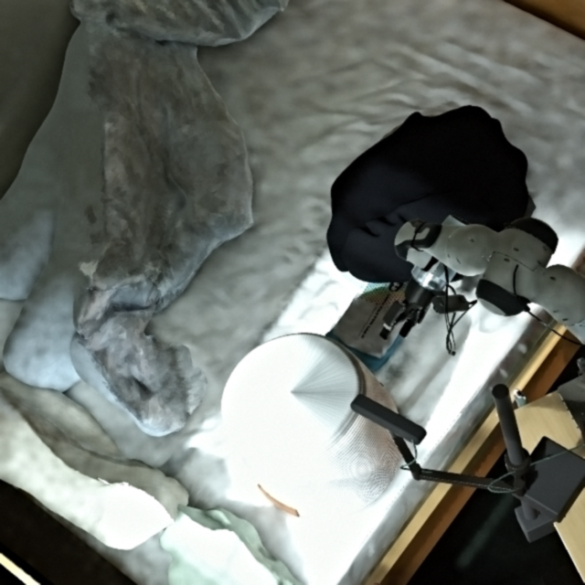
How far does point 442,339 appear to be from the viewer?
4109 mm

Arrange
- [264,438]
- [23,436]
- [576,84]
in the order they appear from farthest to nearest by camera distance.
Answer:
[576,84] > [23,436] > [264,438]

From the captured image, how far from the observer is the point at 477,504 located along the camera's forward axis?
4576 mm

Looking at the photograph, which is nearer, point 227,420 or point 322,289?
point 227,420

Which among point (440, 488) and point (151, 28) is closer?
point (440, 488)

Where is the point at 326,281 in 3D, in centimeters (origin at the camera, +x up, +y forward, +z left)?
(2.8, 426.4, -9.1)

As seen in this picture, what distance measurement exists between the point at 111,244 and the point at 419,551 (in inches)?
44.51

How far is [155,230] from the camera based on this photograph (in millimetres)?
4279

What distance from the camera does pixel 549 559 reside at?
14.635 ft

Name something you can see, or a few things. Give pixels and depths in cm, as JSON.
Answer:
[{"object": "grey blanket", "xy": [175, 186], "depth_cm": 435.8}, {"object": "large white cylinder", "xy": [326, 442], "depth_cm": 365.3}, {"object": "pillow", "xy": [108, 507], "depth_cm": 392.1}]

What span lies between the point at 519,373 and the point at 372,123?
804 millimetres

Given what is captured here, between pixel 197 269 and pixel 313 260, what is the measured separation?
1.055 feet

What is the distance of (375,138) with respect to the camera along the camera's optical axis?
4410 millimetres

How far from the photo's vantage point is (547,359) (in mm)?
4223

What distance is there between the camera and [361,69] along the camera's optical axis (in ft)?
14.853

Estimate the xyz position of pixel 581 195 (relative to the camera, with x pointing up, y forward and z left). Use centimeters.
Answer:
(25.5, 419.3, -75.7)

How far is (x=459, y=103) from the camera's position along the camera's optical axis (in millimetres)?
4409

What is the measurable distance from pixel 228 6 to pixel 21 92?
638 millimetres
